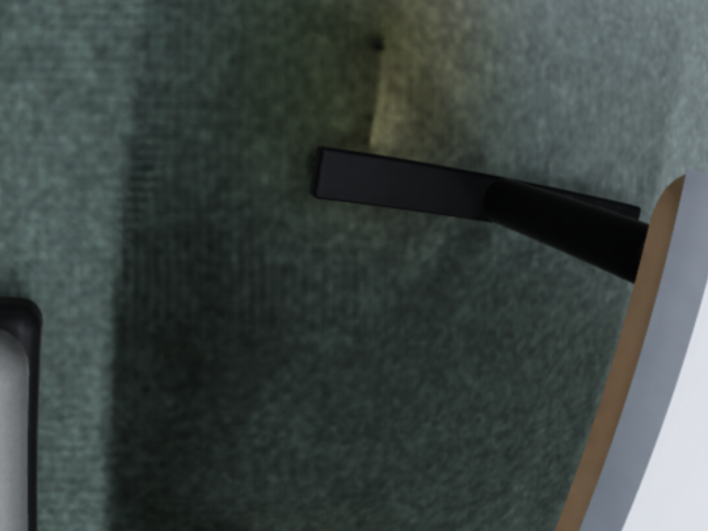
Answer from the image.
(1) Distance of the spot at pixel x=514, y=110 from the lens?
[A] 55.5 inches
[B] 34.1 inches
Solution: B
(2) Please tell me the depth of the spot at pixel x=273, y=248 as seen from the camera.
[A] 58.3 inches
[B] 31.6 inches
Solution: B
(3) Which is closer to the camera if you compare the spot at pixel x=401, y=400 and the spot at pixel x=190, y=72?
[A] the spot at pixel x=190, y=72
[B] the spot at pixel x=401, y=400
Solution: A
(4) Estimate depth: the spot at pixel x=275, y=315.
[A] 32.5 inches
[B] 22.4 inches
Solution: A
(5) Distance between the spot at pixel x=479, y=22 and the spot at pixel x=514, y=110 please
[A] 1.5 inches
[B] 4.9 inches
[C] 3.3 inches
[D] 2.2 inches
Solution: B
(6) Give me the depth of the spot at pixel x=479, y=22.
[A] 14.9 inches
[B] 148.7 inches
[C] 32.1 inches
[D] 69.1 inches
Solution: C
